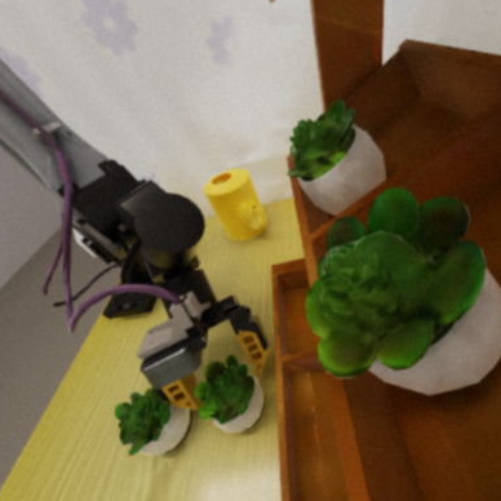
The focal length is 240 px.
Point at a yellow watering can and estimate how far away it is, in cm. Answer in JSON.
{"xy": [236, 200], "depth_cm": 44.4}
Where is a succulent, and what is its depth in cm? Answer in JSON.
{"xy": [329, 178], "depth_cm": 16.1}
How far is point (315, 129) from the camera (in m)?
0.15
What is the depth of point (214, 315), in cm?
26.3
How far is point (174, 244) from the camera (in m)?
0.21
